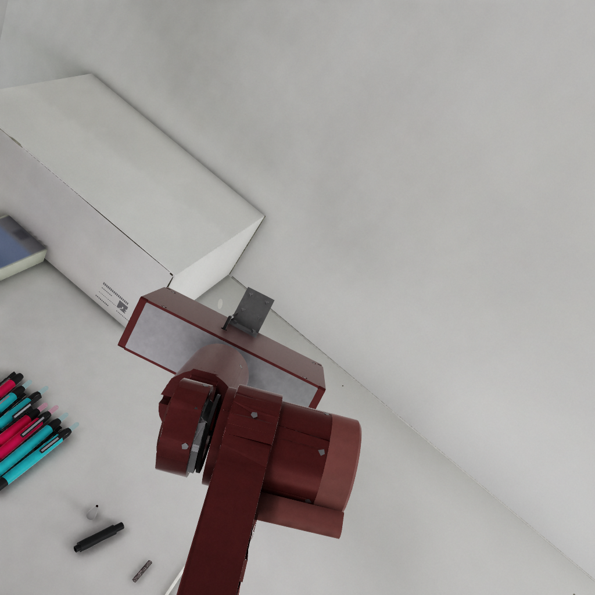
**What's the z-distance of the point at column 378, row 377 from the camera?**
0.863 m

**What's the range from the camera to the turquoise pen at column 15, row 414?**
0.579 m

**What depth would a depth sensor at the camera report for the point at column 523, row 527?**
0.851 m

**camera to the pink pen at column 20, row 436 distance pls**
0.570 m

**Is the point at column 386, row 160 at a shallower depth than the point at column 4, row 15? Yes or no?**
Yes

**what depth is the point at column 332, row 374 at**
0.866 m

